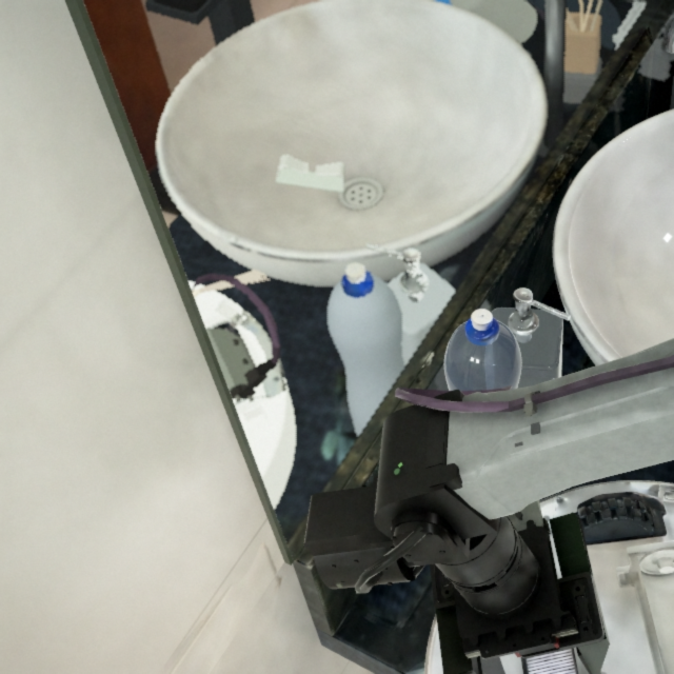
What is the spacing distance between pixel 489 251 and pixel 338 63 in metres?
0.40

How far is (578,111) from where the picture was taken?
45.59 inches

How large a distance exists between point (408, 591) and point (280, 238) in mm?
439

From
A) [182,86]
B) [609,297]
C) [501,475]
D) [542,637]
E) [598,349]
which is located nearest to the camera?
[182,86]

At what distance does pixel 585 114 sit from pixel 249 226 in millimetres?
604

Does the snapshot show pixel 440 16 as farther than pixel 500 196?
No

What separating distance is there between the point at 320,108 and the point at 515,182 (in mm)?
398

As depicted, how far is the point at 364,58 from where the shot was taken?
737 millimetres

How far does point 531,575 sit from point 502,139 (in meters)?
0.40

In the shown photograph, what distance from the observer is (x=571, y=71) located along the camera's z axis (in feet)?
3.60

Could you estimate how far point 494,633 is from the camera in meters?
0.80

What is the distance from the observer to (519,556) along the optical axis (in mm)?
771

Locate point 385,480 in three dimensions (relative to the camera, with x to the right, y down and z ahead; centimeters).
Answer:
(2.9, 8.6, 68.9)

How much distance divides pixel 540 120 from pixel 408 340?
26.0cm

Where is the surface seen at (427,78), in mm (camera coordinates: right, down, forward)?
(64, -185, 826)

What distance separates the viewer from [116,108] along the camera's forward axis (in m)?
0.55

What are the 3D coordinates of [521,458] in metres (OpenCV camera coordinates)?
(0.102, 0.067, 0.641)

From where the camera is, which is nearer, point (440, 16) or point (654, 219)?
point (440, 16)

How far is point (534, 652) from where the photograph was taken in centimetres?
80.0

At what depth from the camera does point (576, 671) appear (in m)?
0.88

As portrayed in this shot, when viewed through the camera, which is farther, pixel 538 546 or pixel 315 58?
pixel 538 546

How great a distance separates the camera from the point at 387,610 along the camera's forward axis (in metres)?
1.03

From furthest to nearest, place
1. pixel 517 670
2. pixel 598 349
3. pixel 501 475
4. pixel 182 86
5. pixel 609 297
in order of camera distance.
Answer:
1. pixel 609 297
2. pixel 598 349
3. pixel 517 670
4. pixel 501 475
5. pixel 182 86
